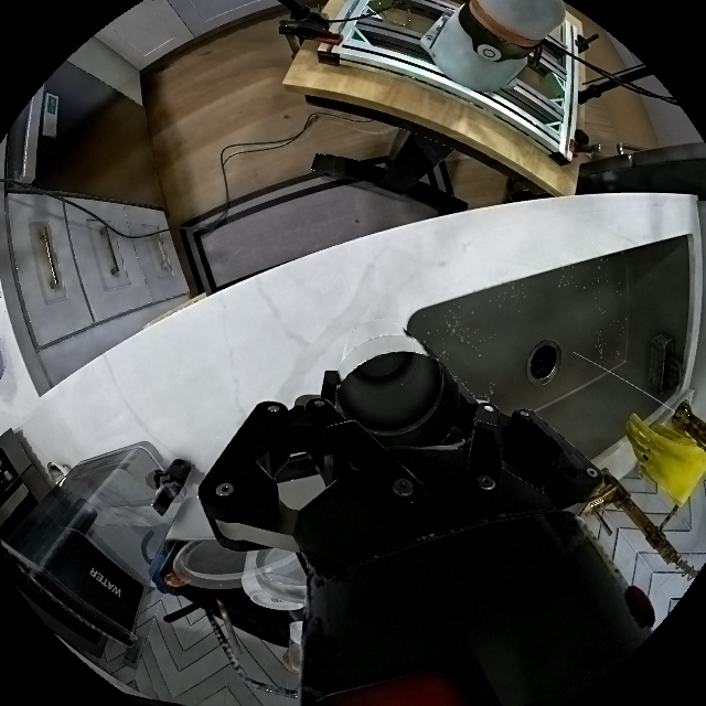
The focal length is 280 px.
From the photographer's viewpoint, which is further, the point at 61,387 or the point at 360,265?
the point at 61,387

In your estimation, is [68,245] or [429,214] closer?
[68,245]

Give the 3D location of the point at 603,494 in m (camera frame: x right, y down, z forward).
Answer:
(0.487, 0.275, 0.344)

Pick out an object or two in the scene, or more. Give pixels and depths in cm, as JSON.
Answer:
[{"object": "drawer", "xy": [51, 281], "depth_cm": 35.1}, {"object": "clear container", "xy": [98, 543], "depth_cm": 15.6}, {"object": "brass tap spout", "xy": [611, 485], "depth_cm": 35.0}, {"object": "yellow rubber glove", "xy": [659, 429], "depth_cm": 26.4}]

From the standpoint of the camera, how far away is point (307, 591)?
4.6 cm

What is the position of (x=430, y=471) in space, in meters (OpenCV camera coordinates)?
(0.025, 0.038, 0.084)

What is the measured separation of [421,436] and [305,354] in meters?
0.157

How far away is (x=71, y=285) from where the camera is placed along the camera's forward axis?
0.417m

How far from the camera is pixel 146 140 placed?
74.3cm

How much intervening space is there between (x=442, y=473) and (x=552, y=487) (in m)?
0.045

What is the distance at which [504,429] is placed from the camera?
0.115 metres

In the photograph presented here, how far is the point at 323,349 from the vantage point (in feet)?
0.922

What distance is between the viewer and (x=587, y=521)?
15.49 inches

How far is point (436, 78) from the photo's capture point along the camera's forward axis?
294 mm

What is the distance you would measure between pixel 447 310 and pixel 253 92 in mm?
1302

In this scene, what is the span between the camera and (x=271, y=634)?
27.5 centimetres

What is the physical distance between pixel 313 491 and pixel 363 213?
1.076m

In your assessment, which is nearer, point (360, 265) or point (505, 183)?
point (360, 265)
